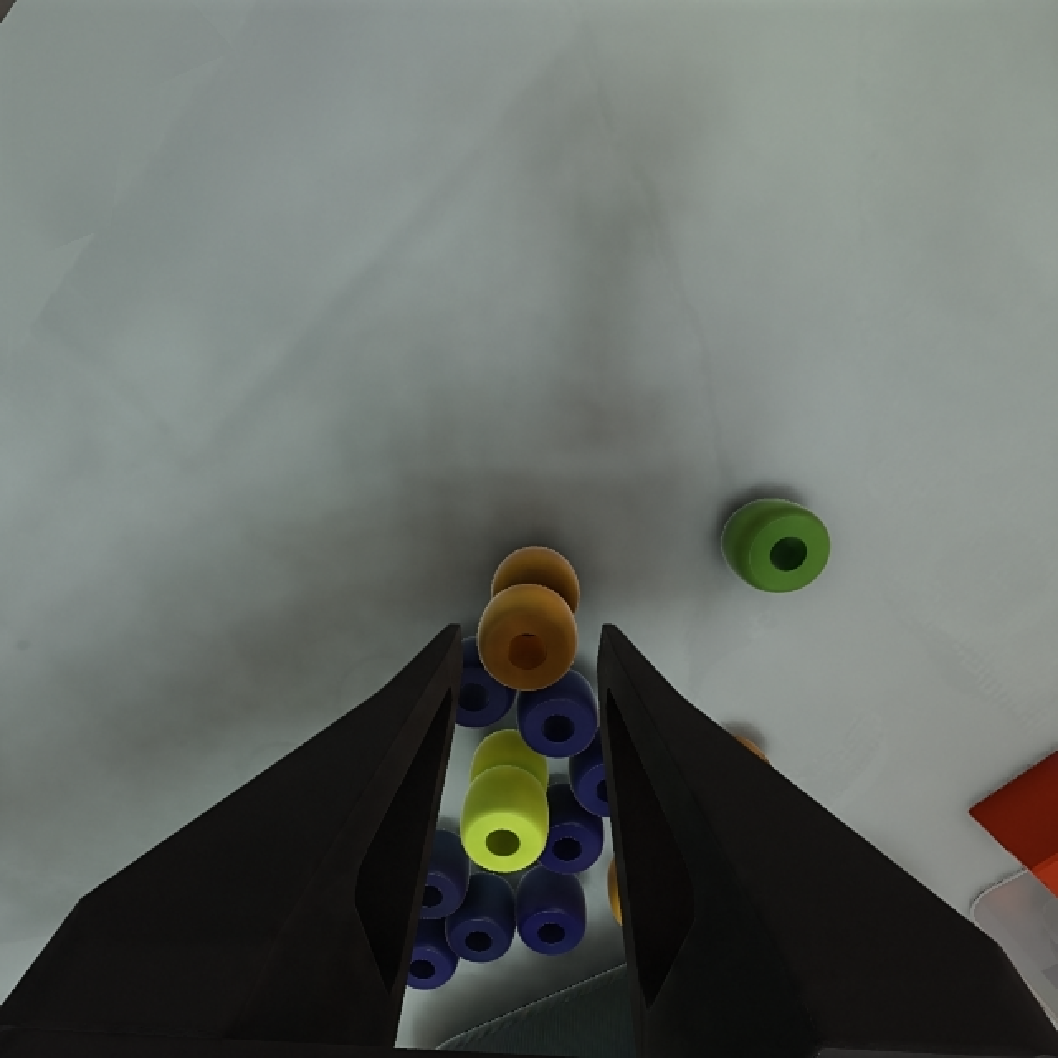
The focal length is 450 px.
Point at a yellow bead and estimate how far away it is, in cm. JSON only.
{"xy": [505, 825], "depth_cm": 13.6}
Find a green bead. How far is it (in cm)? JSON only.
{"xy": [772, 552], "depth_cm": 14.6}
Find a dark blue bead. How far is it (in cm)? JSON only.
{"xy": [491, 903], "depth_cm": 17.5}
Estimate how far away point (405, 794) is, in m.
0.089
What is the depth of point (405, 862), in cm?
8.2
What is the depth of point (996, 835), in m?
0.164
